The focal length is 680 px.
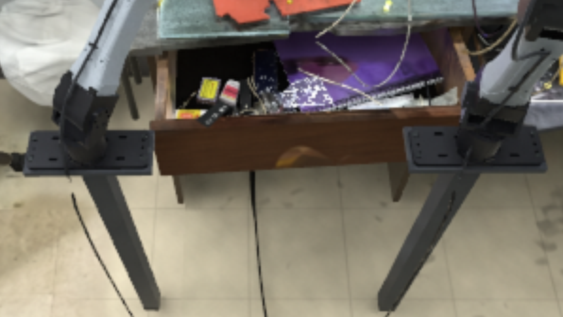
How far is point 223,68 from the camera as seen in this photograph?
4.710 ft

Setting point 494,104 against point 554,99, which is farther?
point 554,99

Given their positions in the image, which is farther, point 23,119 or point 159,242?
point 23,119

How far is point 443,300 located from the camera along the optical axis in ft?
6.06

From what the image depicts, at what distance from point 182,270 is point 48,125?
0.66 m

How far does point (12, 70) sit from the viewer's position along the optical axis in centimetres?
171.7

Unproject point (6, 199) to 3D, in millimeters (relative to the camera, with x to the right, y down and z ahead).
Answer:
(-812, 121, 1934)

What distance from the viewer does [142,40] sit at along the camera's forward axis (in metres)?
1.24

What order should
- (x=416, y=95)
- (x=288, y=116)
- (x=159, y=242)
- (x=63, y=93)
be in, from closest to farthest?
(x=63, y=93), (x=288, y=116), (x=416, y=95), (x=159, y=242)

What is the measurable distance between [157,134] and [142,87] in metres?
1.01

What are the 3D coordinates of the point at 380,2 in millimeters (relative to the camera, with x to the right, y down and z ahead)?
(184, -292, 1289)

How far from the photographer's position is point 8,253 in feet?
6.06

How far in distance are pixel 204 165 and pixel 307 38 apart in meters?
0.35

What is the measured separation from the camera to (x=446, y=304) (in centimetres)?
184.4

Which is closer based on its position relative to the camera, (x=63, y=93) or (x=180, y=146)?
(x=63, y=93)

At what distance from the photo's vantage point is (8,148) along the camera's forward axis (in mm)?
2022

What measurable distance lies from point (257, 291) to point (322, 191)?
358mm

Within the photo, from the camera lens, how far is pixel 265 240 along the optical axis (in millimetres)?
1909

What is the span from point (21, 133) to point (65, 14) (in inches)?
18.47

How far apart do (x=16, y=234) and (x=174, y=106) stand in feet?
2.65

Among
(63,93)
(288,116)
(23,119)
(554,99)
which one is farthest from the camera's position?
(23,119)

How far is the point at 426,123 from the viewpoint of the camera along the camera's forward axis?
124.1 cm

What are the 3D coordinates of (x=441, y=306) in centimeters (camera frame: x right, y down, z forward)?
(41.4, 38.8, 184.0)
